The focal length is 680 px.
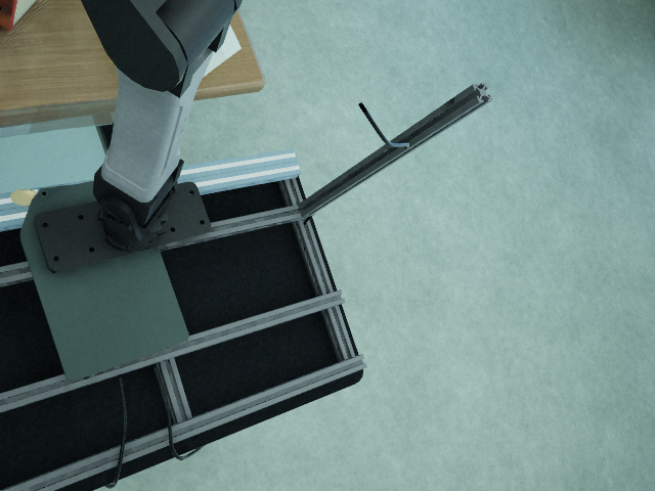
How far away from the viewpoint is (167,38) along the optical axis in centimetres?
44.6

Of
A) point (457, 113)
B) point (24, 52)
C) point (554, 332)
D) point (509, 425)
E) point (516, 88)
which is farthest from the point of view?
point (516, 88)

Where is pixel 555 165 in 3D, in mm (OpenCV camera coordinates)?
(777, -274, 2328)

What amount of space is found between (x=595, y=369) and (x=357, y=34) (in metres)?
1.28

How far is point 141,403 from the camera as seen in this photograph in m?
0.81

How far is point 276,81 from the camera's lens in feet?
6.02

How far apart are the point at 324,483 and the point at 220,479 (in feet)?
0.85

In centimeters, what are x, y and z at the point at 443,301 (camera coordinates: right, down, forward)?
(32.7, 15.7, 191.8)

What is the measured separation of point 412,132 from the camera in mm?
736

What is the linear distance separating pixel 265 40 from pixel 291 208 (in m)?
1.04

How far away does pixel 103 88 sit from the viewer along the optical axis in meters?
0.86

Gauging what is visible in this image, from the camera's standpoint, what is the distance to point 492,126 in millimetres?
2221

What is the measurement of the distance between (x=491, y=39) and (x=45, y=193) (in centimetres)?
190.4

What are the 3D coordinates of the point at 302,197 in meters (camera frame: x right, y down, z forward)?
(-0.037, -0.070, 1.009)

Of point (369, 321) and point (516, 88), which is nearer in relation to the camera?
point (369, 321)

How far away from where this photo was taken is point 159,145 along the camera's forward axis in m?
0.59

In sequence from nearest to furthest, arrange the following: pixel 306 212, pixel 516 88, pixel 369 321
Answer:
pixel 306 212, pixel 369 321, pixel 516 88

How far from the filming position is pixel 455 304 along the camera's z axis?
1.94 m

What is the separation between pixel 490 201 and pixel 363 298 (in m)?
0.60

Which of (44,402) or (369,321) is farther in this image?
(369,321)

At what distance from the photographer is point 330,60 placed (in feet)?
6.39

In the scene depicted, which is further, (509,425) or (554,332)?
(554,332)

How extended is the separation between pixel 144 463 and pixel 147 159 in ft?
1.26
